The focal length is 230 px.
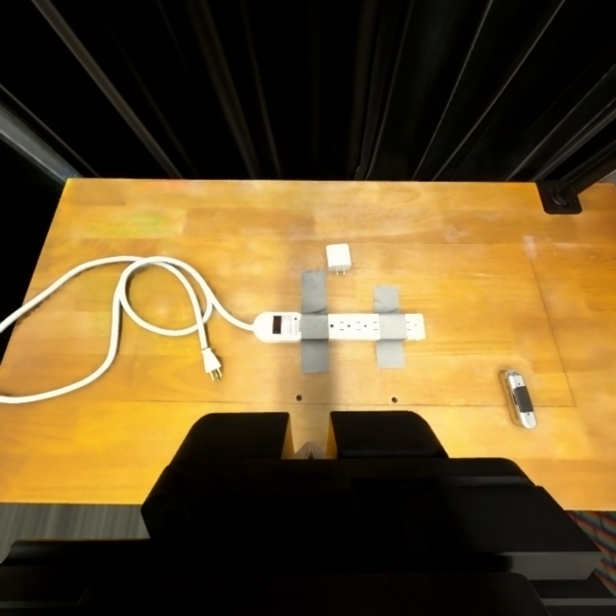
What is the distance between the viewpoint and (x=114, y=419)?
0.368 meters

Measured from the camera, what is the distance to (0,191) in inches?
15.79

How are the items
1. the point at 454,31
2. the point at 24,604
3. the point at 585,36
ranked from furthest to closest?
the point at 585,36, the point at 454,31, the point at 24,604

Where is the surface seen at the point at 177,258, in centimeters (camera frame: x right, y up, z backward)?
(-25.7, 9.8, -44.6)

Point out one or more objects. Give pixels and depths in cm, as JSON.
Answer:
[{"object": "white power cord", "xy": [140, 263], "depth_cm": 41.4}, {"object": "duct tape", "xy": [390, 311], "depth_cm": 41.5}, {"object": "white power strip", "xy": [353, 325], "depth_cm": 38.2}]

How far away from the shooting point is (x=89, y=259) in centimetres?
44.5

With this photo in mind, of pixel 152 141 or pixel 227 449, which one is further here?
pixel 152 141

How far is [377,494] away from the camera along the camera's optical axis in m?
0.033

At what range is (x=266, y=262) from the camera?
444mm

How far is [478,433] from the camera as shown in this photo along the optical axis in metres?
0.363

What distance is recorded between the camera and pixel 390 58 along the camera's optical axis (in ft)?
1.020

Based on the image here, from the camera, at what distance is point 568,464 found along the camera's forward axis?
13.85 inches

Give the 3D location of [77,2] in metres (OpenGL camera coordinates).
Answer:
(-0.294, 0.390, -0.289)

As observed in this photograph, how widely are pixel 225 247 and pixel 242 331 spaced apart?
17.5 cm

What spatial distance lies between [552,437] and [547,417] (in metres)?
0.030

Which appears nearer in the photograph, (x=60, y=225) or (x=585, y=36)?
(x=585, y=36)

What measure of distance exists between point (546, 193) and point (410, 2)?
0.458 meters

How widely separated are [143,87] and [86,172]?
0.295 metres
